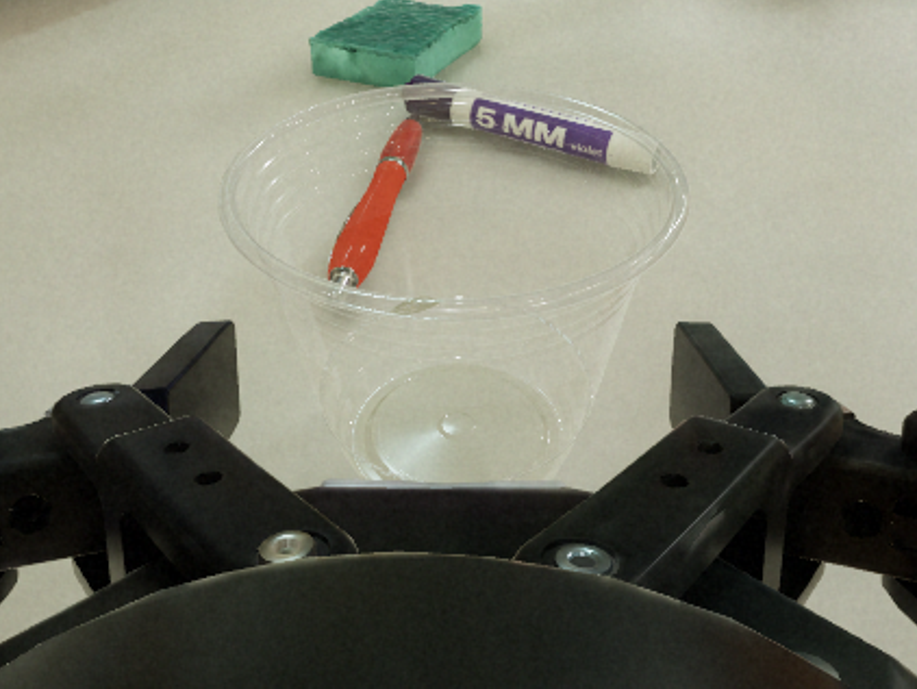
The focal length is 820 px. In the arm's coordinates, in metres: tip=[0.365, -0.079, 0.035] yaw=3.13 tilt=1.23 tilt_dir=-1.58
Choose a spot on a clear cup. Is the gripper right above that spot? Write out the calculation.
Clear cup: at (492, 277)
Where the gripper would land: (454, 475)
Offset right in the picture: about 0.009 m
Offset up in the picture: about 0.050 m
Picture right, in the arm's axes = (cos(yaw), sin(yaw)) = (cos(3.13), sin(3.13)) = (-1.000, 0.012)
Picture up, in the arm's axes = (-sin(yaw), cos(yaw)) = (-0.012, -1.000)
Move = offset right * picture right + offset up * picture up = 0.009 * (-1.000, 0.012) + 0.050 * (-0.012, -1.000) = (-0.010, -0.050) m
Target = tip + move = (0.365, -0.079) + (-0.010, -0.050) = (0.355, -0.129) m
Length of the move = sqrt((-0.010)^2 + (-0.050)^2) = 0.051 m
Lined up (within 0.02 m)? 0.051 >= 0.02, so no
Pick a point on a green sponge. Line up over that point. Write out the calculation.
Green sponge: at (405, 53)
Where the gripper would land: (454, 475)
Offset right in the picture: about -0.028 m
Offset up in the picture: about 0.247 m
Picture right, in the arm's axes = (cos(yaw), sin(yaw)) = (cos(3.13), sin(3.13)) = (-1.000, 0.012)
Picture up, in the arm's axes = (-sin(yaw), cos(yaw)) = (-0.012, -1.000)
Move = offset right * picture right + offset up * picture up = -0.028 * (-1.000, 0.012) + 0.247 * (-0.012, -1.000) = (0.025, -0.247) m
Target = tip + move = (0.365, -0.079) + (0.025, -0.247) = (0.390, -0.326) m
Length of the move = sqrt(0.025^2 + (-0.247)^2) = 0.248 m
Lined up before the move (within 0.02 m)? 0.248 >= 0.02, so no
